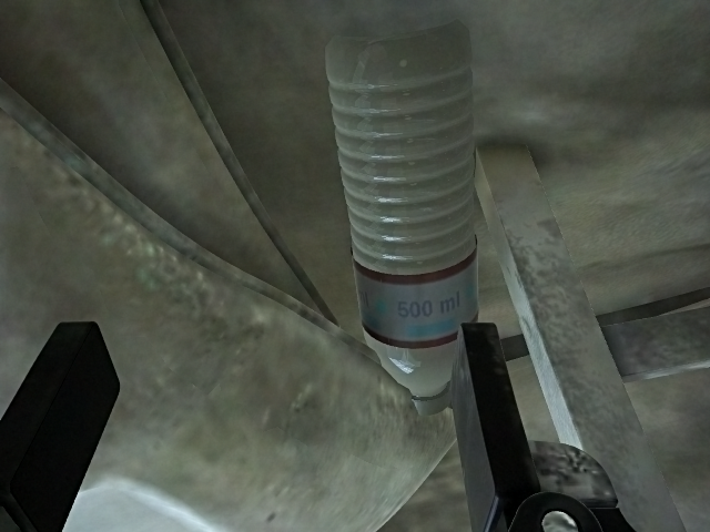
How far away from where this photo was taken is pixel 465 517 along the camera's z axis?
39.9 cm

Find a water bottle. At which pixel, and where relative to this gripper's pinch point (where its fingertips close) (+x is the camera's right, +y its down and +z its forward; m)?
(395,163), offset (0.032, -0.055, 0.108)

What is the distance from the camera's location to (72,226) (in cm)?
15.2

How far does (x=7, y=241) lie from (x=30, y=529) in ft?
0.249

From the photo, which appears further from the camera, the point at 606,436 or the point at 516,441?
the point at 606,436

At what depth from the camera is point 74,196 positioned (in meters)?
0.150

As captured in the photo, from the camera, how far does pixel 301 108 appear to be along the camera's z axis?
282 millimetres

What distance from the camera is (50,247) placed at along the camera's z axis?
14.9cm

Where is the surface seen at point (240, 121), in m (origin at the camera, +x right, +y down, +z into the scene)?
(-0.057, -0.072, 0.288)

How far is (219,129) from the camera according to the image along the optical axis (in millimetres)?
211

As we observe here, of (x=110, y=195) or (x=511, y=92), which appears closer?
(x=110, y=195)

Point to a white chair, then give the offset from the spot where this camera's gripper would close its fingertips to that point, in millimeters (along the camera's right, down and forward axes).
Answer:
(553, 313), offset (105, 8, 135)

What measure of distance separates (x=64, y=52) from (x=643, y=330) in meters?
0.250

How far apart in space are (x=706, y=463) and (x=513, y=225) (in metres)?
0.248

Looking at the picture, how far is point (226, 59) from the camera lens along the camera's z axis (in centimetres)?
24.5

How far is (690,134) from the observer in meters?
0.324

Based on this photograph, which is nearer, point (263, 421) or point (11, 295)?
point (11, 295)

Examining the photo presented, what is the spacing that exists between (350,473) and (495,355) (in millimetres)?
186

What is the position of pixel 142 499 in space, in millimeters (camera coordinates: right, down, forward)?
(-70, 77, 192)
